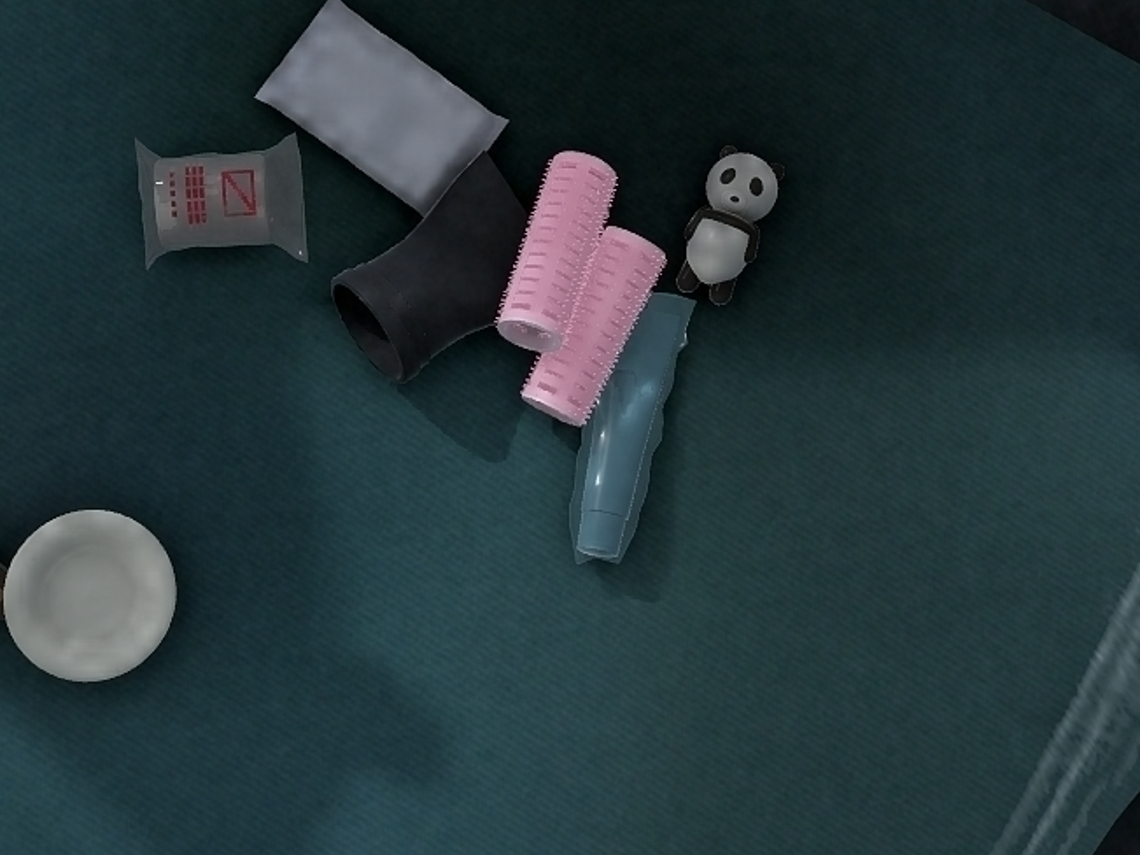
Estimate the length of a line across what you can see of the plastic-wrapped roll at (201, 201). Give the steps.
Actual span ≈ 6.2 cm
Edges: (142, 204), (302, 197)
Span in the image = √((302 - 142)² + (204 - 197)²) = 160 px
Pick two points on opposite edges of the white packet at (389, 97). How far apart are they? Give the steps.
Actual span ≈ 5.0 cm
Edges: (346, 157), (418, 58)
Span in the image = √((418 - 346)² + (157 - 58)²) = 122 px
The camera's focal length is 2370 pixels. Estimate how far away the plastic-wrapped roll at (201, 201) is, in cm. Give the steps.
Depth = focal length × actual span / span in the image = 2370 × 6.2 / 160 = 91.8 cm
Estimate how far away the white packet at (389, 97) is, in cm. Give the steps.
Depth = focal length × actual span / span in the image = 2370 × 5.0 / 122 = 97.1 cm
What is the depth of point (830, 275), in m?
0.99
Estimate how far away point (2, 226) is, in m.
0.95
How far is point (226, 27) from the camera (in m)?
0.96
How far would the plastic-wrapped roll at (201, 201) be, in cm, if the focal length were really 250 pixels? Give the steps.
Depth = focal length × actual span / span in the image = 250 × 6.2 / 160 = 9.7 cm
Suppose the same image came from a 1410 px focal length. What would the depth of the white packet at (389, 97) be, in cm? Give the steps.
Depth = focal length × actual span / span in the image = 1410 × 5.0 / 122 = 57.8 cm
